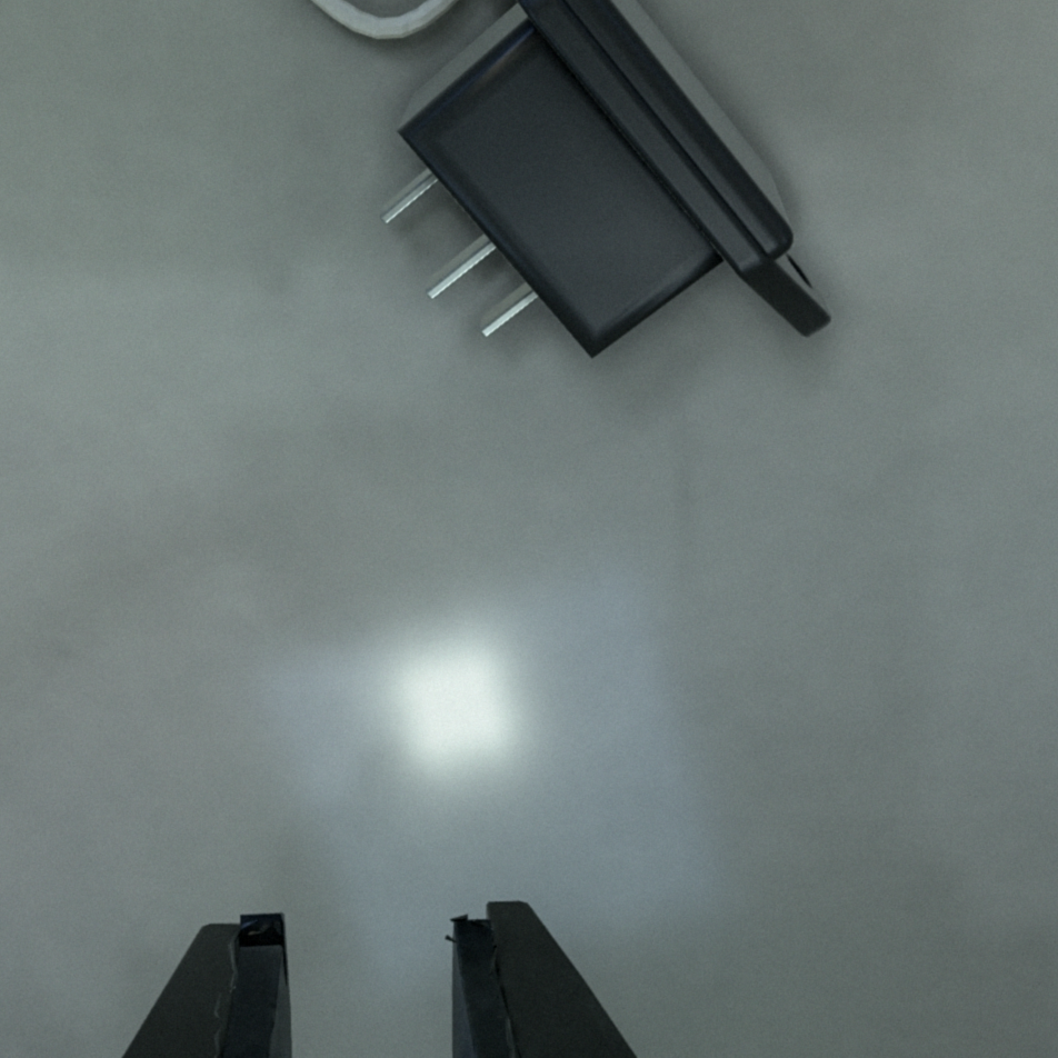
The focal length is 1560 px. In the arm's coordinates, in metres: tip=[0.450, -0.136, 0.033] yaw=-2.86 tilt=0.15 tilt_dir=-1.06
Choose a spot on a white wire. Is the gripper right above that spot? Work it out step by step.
White wire: pixel (441, 6)
Going straight down, the gripper lands at: (381, 567)
Offset right in the image ≈ 0.007 m
Offset up in the image ≈ 0.055 m
Image right, in the arm's axes = (cos(yaw), sin(yaw)) = (cos(-2.86), sin(-2.86)) = (-0.961, -0.278)
Image up, in the arm's axes = (-sin(yaw), cos(yaw)) = (0.278, -0.961)
Move = offset right × image right + offset up × image up = 0.007 × (-0.961, -0.278) + 0.055 × (0.278, -0.961) = (0.009, -0.055) m
New position = tip + move = (0.450, -0.136) + (0.009, -0.055) = (0.459, -0.191) m
Distance to move = √(0.009² + (-0.055)²) = 0.056 m
Lined up (within 0.02 m)? 0.056 ≥ 0.02, so no
